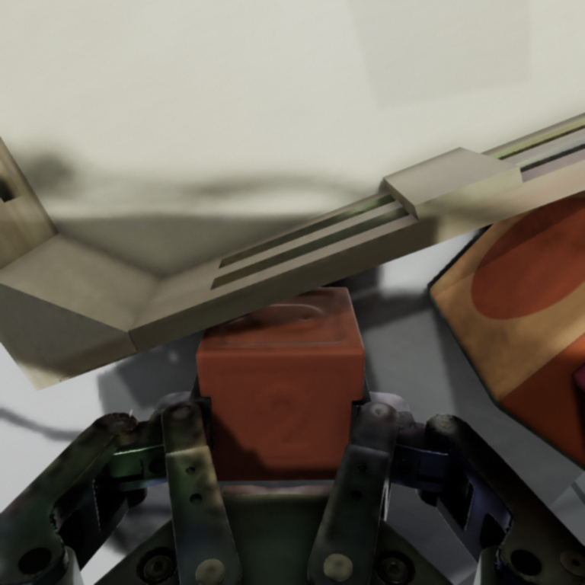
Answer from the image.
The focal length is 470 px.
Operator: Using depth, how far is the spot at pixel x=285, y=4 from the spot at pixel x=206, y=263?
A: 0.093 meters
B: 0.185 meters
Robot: A
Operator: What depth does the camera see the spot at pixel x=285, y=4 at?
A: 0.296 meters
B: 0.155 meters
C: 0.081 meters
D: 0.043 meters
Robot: B
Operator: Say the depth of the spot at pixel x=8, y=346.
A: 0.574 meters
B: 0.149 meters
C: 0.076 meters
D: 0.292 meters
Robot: B
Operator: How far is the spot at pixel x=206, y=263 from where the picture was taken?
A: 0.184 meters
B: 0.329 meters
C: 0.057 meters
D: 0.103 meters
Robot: A
